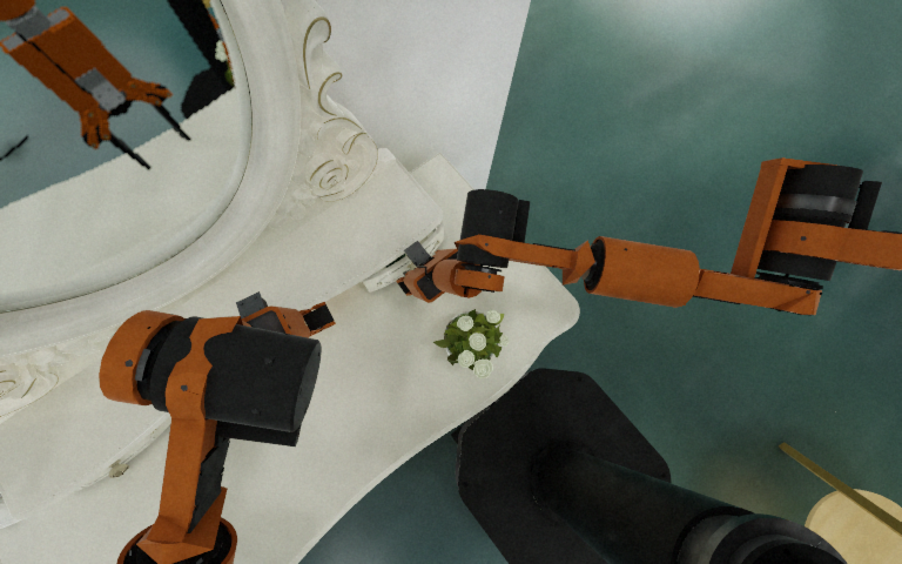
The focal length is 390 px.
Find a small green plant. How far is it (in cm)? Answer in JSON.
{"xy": [476, 329], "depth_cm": 62.1}
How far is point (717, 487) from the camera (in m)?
1.36
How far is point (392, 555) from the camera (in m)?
1.26
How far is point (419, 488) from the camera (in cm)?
132.2
